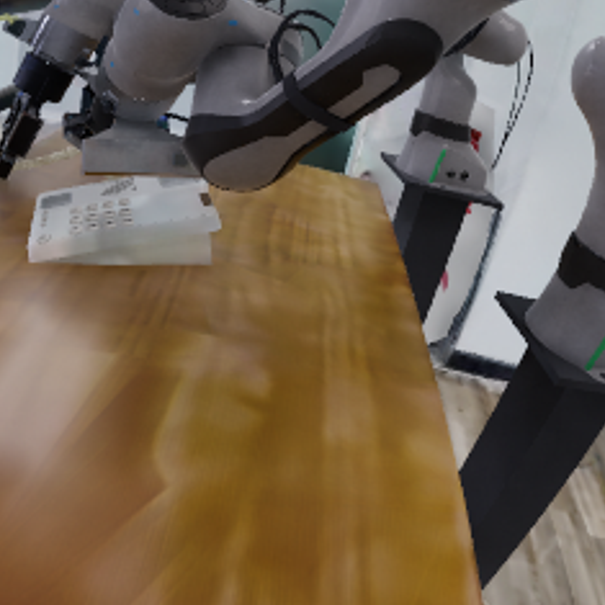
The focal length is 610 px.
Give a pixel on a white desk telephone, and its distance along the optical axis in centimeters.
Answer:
(137,214), 65.5 centimeters

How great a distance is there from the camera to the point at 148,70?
507 mm

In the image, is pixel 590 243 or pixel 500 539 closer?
pixel 590 243

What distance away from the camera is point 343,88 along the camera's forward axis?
42.7cm

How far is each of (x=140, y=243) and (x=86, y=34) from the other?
1.025 ft

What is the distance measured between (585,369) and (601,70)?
350mm

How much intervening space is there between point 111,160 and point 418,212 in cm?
82.6

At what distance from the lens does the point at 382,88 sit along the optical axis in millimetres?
429

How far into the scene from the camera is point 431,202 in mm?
1273

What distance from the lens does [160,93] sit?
552mm

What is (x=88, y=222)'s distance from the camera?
0.643 meters

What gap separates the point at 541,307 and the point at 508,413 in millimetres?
188

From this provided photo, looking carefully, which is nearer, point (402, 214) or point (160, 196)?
point (160, 196)

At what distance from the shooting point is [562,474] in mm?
839

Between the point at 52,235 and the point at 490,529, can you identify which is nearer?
the point at 52,235

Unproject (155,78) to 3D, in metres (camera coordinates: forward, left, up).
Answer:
(0.518, 0.125, 0.204)

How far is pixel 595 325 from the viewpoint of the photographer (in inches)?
27.21

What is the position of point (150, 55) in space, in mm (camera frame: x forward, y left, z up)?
(486, 122, 214)
